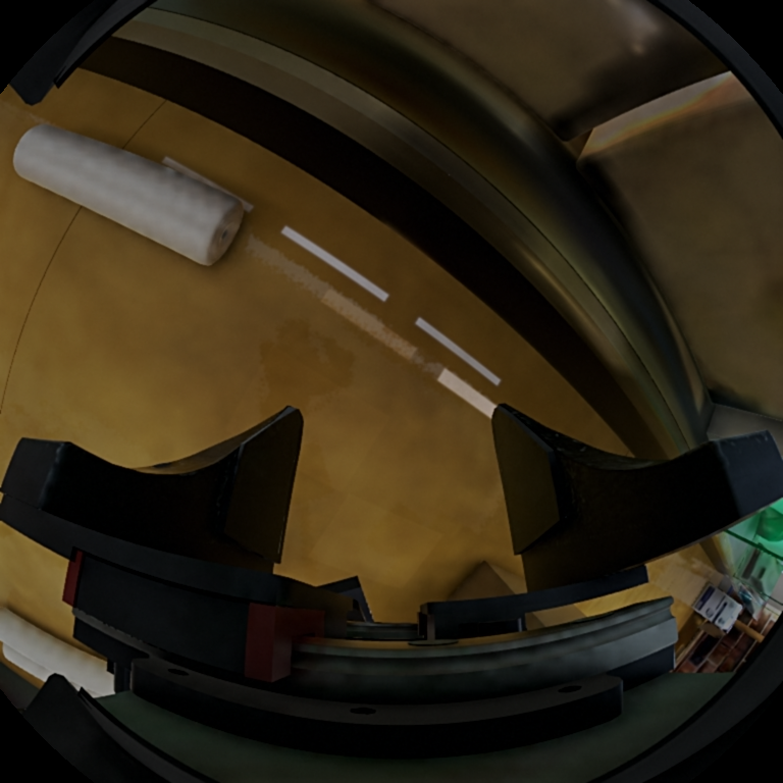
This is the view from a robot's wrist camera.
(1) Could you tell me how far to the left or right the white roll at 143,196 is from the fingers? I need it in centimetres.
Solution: The TCP must translate sideways to align with the white roll at 143,196, by 19.4 cm left.
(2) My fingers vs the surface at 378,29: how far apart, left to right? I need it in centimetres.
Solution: In the left-right direction, the surface at 378,29 is displaced from the claw by 0.7 cm left.
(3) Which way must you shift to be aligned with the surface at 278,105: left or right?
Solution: With respect to the fingers, the surface at 278,105 is located on the left.
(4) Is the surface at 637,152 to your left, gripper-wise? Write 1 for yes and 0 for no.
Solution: 0
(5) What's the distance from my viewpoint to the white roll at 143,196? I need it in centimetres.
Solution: The estimated depth of the white roll at 143,196 from the camera is 18.1 cm.
